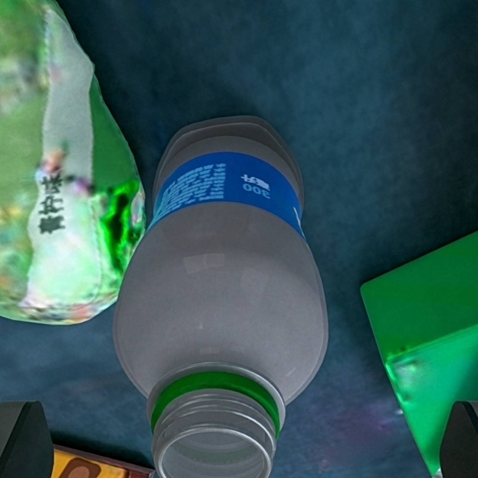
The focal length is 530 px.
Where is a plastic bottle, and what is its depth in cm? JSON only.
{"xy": [198, 360], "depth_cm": 12.1}
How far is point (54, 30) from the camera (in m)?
0.181
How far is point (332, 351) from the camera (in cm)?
30.1
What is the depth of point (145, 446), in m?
0.345
